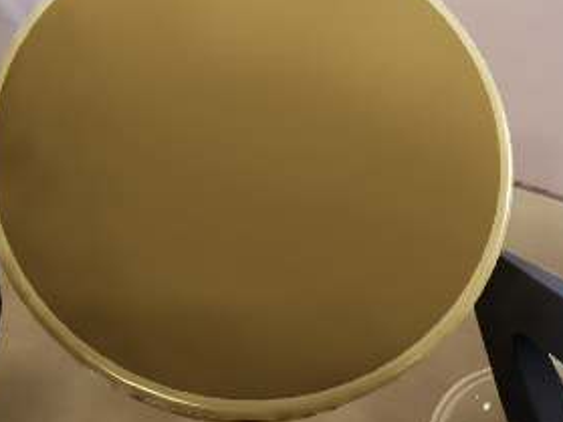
Work out how far the point at (374, 334) is from the camera's viewpoint. 10.1 centimeters
the depth at the point at (295, 390)? 9.8 centimeters
I'm checking: the point at (410, 53) further than 22 centimeters from the camera? no
What's the camera depth reading for the point at (382, 79)? 11.2 centimeters
I want to know how far the point at (382, 79) is from the point at (210, 303). 4.7 centimeters
